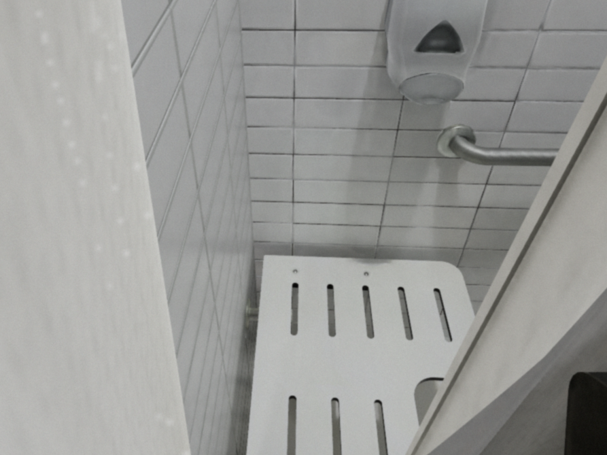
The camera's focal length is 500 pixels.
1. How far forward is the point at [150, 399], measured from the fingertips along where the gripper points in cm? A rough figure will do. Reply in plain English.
4 cm or so.
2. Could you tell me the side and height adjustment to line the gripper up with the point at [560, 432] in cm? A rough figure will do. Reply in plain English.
About 10 cm to the right and 6 cm down.
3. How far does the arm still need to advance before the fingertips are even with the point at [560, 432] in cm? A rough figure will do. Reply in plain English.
9 cm from the fingertips.
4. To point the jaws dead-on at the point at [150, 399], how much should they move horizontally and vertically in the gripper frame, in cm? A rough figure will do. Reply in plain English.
In the gripper's own frame, pointing the fingers straight at the point at [150, 399] calls for a shift of 3 cm to the left and 2 cm down.
